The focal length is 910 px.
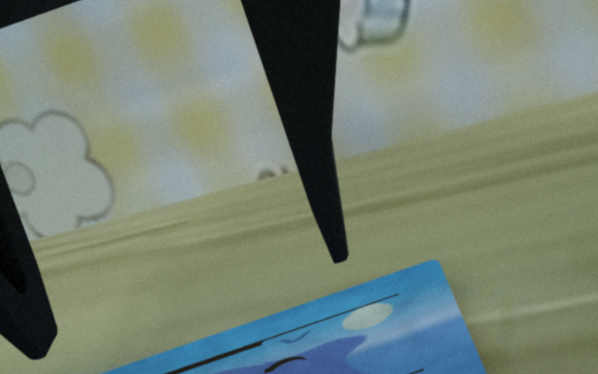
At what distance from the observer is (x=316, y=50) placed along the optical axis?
0.170m

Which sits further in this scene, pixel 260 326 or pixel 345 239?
pixel 260 326

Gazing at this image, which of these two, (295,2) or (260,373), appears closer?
(295,2)

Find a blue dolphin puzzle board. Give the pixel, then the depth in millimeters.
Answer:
(445, 332), 216 millimeters

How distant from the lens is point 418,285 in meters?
0.243

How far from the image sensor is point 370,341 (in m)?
0.224

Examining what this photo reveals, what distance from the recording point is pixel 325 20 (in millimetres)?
167

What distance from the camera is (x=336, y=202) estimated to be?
0.195 m

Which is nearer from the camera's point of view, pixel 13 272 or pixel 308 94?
pixel 308 94

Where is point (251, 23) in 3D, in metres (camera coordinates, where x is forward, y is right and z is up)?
(0.165, -0.009, 0.029)

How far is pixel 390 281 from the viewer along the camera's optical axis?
251 mm

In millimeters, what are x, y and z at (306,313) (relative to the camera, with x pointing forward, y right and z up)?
(251, 2, -35)

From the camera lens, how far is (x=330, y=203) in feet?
0.638

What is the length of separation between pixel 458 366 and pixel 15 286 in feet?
0.347

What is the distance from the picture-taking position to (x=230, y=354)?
0.811ft

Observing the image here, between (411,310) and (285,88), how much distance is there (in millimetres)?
82

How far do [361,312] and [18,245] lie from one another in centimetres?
8.9

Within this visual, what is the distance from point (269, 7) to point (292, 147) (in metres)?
0.032
